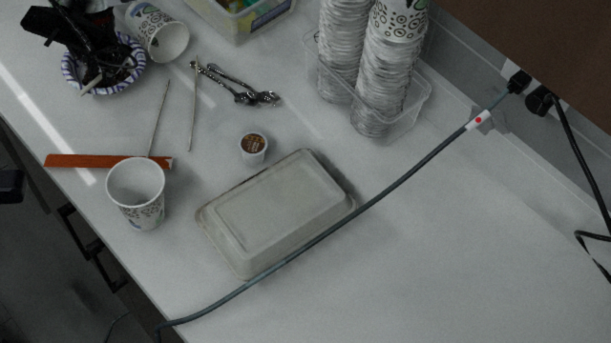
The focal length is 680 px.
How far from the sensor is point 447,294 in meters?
1.085

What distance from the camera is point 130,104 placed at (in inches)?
49.28

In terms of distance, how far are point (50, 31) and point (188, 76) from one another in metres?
0.301

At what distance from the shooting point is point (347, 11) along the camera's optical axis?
107.8cm

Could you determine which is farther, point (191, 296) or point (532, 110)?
point (191, 296)

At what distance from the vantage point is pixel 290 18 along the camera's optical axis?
1.382 meters

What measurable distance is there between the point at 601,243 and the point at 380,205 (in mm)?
358

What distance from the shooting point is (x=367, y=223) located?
1.145 m

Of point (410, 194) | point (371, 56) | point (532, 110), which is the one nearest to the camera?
point (532, 110)

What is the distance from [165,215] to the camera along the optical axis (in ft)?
3.725

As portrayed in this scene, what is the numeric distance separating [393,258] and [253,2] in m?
0.593

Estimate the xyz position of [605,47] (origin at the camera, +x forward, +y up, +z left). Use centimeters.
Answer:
(45.7, 8.4, -20.2)

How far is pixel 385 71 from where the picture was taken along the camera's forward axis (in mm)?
1066

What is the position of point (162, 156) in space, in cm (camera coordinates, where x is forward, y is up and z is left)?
(119.1, 2.6, 25.0)

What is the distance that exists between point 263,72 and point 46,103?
40.4 centimetres

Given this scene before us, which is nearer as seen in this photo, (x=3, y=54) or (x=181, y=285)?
(x=181, y=285)

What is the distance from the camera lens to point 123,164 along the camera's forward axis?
3.464 feet

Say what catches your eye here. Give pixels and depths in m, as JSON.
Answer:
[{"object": "clear cup holder", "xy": [377, 135], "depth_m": 1.200}, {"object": "paper cup", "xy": [136, 177], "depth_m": 1.092}, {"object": "clear plastic bin", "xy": [237, 26], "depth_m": 1.264}, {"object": "small cup", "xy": [254, 146], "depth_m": 1.162}]
